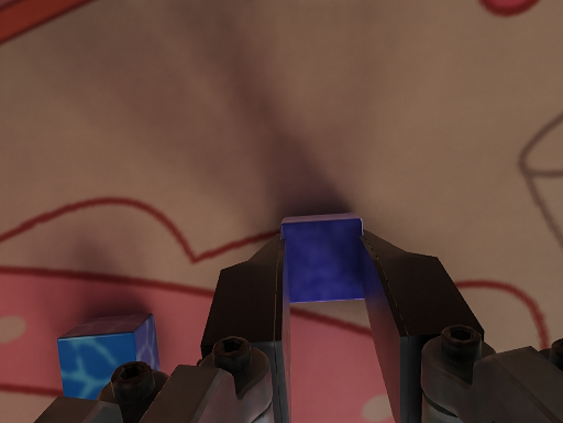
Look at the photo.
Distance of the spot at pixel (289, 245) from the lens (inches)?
4.9 in.
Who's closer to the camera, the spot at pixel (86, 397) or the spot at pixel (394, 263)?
The spot at pixel (394, 263).
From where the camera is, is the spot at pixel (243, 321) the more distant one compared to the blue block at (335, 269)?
No.
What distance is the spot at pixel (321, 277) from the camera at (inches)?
5.0 in.
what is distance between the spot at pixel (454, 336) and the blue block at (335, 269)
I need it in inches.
2.2 in.
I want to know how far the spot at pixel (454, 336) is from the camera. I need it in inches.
2.8 in.
